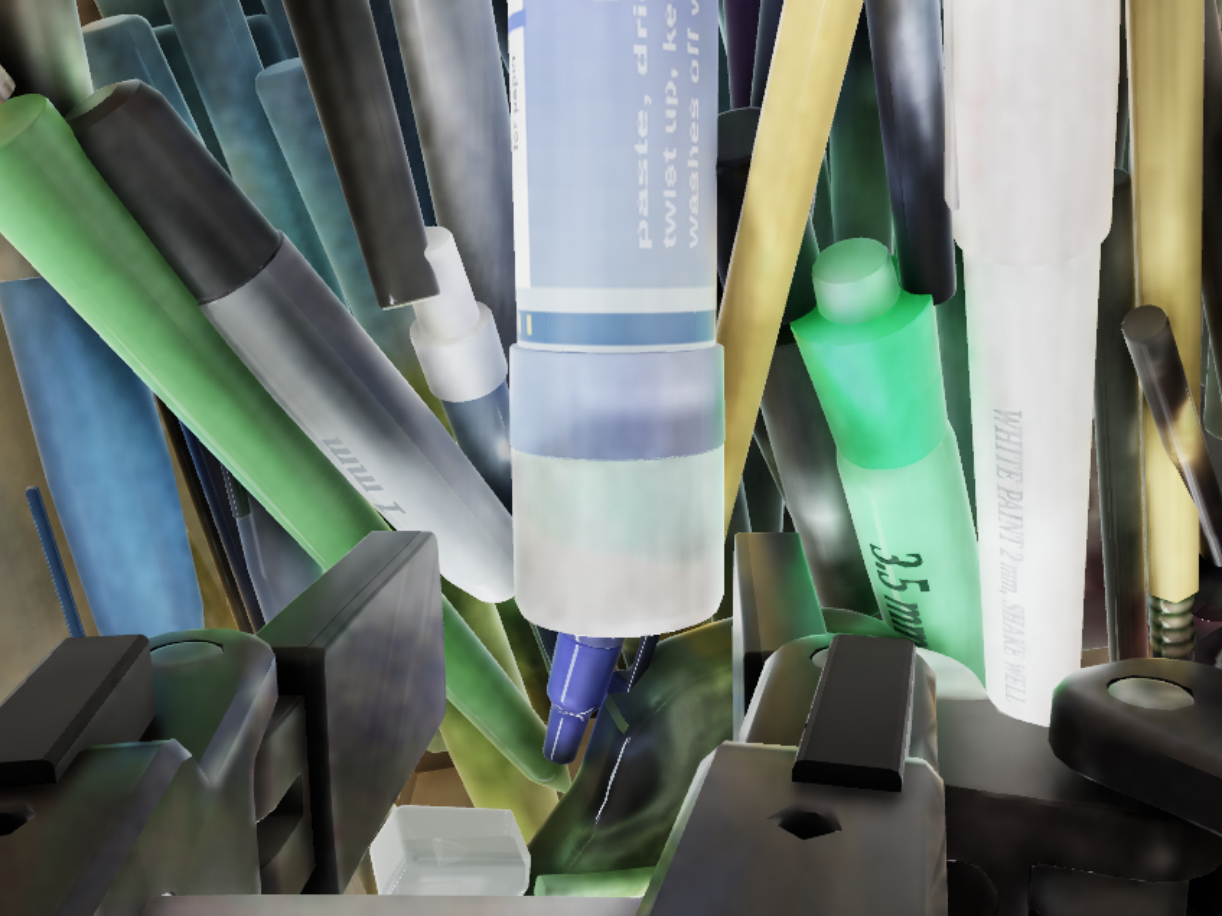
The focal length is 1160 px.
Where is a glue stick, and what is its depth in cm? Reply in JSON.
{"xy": [651, 176], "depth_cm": 11.9}
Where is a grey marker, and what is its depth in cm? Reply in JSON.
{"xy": [371, 446], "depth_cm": 13.0}
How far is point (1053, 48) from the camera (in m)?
0.110
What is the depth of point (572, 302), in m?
0.121
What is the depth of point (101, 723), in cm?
6.0
